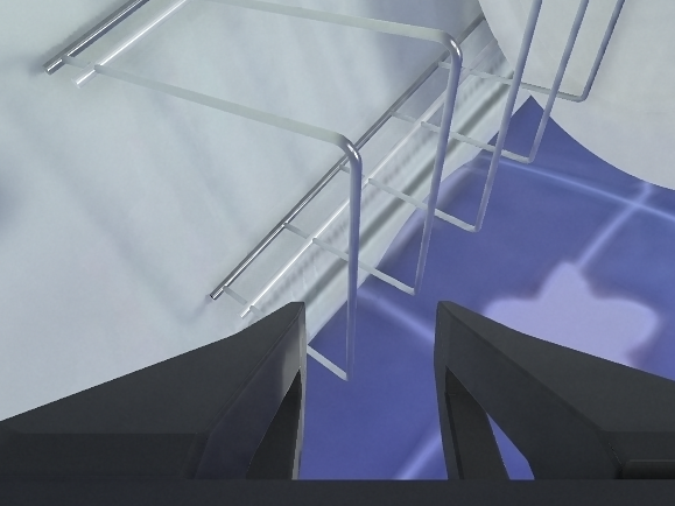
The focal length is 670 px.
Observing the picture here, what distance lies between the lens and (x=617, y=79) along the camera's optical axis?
0.247 metres

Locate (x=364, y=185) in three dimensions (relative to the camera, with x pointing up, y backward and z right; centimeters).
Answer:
(2.8, -27.8, 1.1)

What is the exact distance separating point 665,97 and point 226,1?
15.4 centimetres

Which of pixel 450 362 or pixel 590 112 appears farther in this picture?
pixel 590 112

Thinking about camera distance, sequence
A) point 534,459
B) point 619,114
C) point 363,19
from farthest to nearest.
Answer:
point 619,114, point 363,19, point 534,459

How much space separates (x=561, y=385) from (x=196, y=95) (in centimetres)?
11.3

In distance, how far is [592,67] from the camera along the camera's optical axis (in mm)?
250

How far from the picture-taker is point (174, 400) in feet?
0.205

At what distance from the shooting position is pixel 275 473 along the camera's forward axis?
107 mm

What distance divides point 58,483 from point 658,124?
24.4 cm

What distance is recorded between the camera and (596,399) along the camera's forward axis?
0.062 metres

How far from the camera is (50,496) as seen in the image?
4.8cm

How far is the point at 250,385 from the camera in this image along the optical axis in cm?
7.1

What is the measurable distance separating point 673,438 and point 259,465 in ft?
0.232

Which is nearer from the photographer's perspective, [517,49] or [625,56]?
[625,56]

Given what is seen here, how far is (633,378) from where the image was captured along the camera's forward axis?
0.070 m

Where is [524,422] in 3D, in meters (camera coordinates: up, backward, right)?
(-0.019, -0.073, 0.020)
